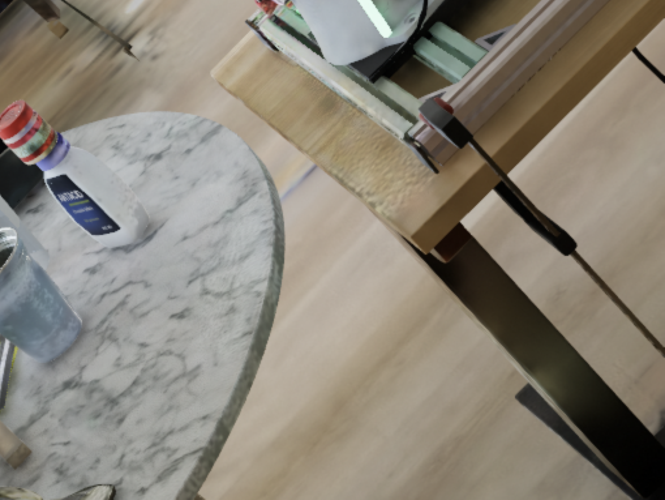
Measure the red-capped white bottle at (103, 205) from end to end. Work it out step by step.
Physical size: about 11.8 cm
Edges: (60, 162), (138, 240)
Size in the image = sqrt((138 - 60)^2 + (240 - 162)^2) = 110 px
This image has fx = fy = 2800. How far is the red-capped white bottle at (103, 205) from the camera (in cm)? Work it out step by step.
Distance = focal length * physical size / size in the image = 2800 * 11.8 / 110 = 300.4 cm
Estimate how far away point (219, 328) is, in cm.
265.4
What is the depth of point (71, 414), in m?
2.73
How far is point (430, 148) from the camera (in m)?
2.63
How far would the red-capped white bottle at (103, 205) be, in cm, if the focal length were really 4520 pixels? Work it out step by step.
Distance = focal length * physical size / size in the image = 4520 * 11.8 / 110 = 484.9 cm
